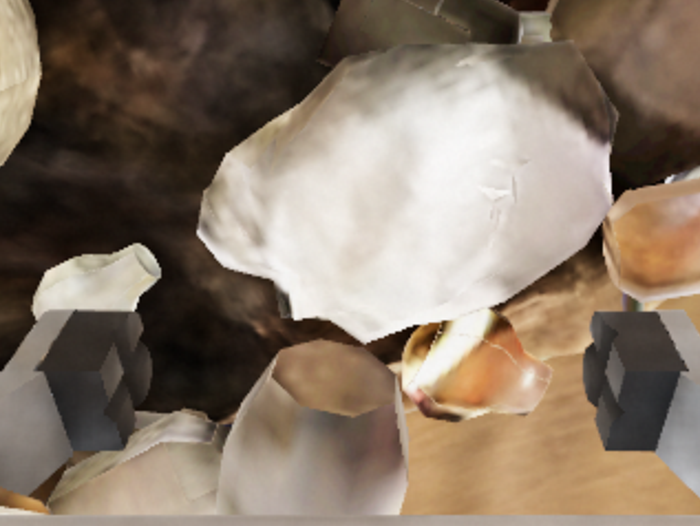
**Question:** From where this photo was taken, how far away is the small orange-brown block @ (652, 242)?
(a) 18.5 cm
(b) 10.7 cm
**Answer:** (a)

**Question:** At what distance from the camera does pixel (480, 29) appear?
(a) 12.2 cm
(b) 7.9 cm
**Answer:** (a)

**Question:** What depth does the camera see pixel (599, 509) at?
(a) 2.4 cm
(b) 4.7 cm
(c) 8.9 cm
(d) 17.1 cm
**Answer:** (d)

